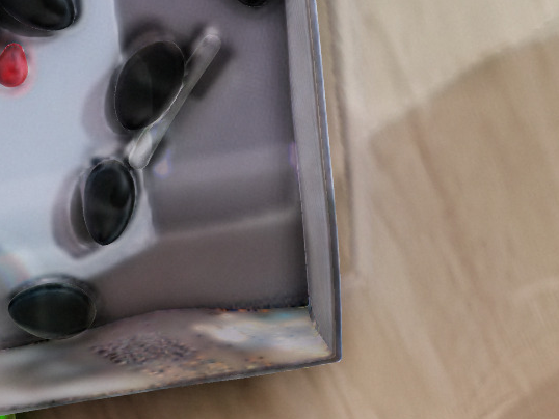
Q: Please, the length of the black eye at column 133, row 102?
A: Around 1.3 centimeters
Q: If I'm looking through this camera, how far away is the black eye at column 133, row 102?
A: Around 15.9 centimeters
